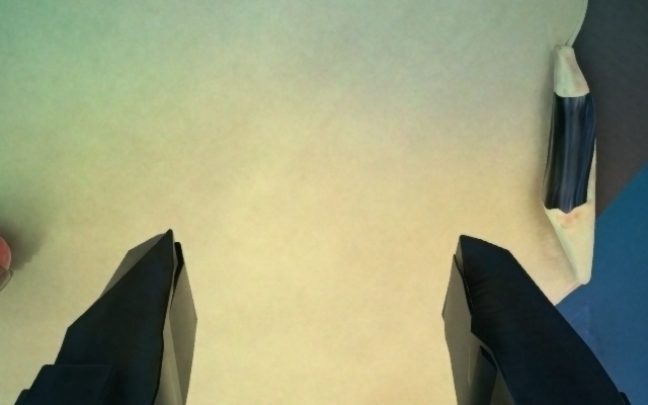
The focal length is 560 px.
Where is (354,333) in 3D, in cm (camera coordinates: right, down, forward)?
(1.5, 6.2, 26.6)

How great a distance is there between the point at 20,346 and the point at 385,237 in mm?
167

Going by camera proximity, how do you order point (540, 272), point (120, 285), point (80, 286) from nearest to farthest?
1. point (120, 285)
2. point (80, 286)
3. point (540, 272)

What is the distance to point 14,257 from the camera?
22.9 cm

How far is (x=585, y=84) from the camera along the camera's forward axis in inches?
8.43

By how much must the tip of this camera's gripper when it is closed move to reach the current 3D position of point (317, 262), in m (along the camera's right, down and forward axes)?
(-0.003, 0.010, 0.123)

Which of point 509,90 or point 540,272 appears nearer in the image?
point 509,90

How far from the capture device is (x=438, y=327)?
0.270 m

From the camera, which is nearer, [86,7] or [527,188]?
[86,7]

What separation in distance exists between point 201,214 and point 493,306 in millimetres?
154

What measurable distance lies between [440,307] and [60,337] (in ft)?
0.564

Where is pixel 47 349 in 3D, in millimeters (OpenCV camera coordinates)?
(-123, 65, 251)

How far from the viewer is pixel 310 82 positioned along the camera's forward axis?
21.1 centimetres

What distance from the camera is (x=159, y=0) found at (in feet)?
0.631

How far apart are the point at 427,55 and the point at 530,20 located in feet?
0.130

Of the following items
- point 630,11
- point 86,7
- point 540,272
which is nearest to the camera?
point 86,7

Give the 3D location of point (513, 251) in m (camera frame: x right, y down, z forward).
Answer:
(0.086, 0.022, 0.255)

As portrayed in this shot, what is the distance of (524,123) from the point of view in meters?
0.227

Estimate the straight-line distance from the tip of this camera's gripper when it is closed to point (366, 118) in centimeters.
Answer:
10.9

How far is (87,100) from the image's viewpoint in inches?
8.05

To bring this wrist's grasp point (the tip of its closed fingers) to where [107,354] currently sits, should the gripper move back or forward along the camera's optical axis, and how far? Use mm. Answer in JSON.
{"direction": "back", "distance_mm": 34}

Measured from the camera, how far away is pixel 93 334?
0.091 metres

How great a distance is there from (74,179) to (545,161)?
189 mm

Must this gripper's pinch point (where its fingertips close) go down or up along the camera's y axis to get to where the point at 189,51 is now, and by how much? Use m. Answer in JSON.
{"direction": "up", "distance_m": 0.070}

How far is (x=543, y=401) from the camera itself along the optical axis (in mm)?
79

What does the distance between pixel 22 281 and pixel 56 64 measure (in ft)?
0.310

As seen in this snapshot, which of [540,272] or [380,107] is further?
[540,272]
